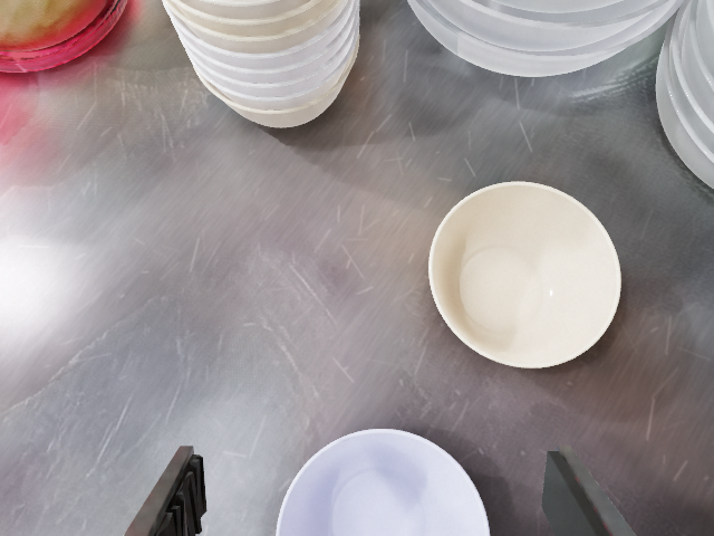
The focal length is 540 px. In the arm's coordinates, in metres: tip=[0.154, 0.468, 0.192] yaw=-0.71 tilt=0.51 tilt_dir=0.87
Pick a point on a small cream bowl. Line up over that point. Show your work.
Small cream bowl: pixel (491, 248)
Where the gripper would land: (367, 447)
Gap right in the image ≈ 0.070 m
Gap up in the image ≈ 0.107 m
Image right, in the arm's axes = (cos(yaw), sin(yaw)) = (cos(-0.71), sin(-0.71)) = (0.758, -0.652)
Image up, in the arm's axes = (-sin(yaw), cos(yaw)) = (0.652, 0.758)
Move = gap right × image right + gap up × image up = 0.070 × (0.758, -0.652) + 0.107 × (0.652, 0.758) = (0.123, 0.035) m
Target = tip + move = (0.154, 0.468) + (0.123, 0.035) = (0.277, 0.503) m
Distance to move = √(0.123² + 0.035²) = 0.128 m
Lined up to begin with (within 0.02 m)? 0.128 ≥ 0.02, so no
